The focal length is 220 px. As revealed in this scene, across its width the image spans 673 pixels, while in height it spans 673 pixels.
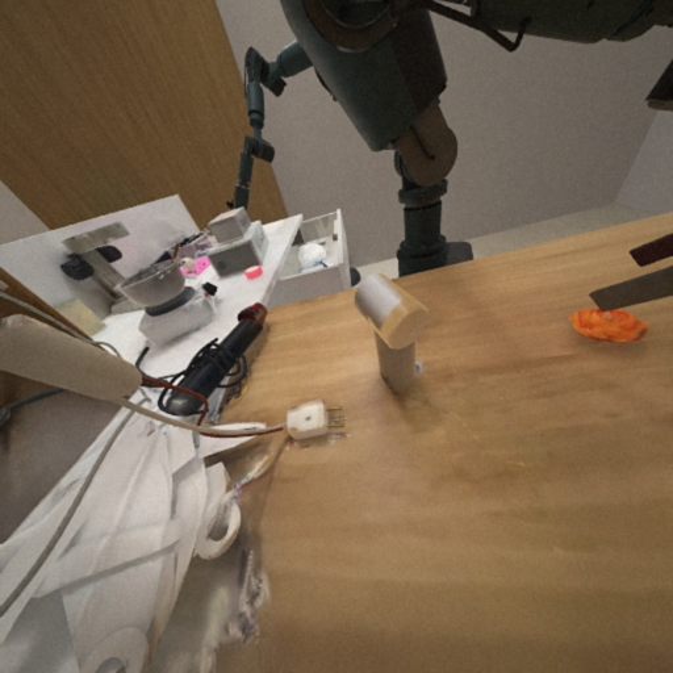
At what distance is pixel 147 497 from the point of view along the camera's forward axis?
0.184 meters

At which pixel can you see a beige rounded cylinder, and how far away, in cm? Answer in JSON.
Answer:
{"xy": [86, 368], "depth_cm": 10.1}

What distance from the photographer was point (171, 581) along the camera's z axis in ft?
0.480

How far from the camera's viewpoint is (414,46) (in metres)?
0.362

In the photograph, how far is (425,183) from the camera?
534mm

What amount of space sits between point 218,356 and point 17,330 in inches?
9.26

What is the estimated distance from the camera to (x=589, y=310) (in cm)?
24.3

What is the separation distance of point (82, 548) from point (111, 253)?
0.830m

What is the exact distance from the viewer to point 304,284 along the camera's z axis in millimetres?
655

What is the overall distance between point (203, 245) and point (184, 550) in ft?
3.560

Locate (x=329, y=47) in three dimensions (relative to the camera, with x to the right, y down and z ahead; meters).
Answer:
(-0.012, -0.472, 0.366)

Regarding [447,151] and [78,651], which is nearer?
[78,651]

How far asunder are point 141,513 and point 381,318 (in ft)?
0.804

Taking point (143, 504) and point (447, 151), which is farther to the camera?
point (447, 151)

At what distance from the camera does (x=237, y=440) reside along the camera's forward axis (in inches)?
8.78

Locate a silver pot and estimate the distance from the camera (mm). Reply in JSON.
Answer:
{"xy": [167, 281], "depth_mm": 431}

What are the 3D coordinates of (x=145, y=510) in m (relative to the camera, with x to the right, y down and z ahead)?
(-0.152, 0.138, 0.178)

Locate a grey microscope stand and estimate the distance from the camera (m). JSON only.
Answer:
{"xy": [93, 260], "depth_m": 0.648}

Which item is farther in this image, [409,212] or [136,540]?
[409,212]

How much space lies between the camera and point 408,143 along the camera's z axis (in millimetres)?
487

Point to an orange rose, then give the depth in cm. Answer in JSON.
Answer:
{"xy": [625, 322], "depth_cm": 22.1}
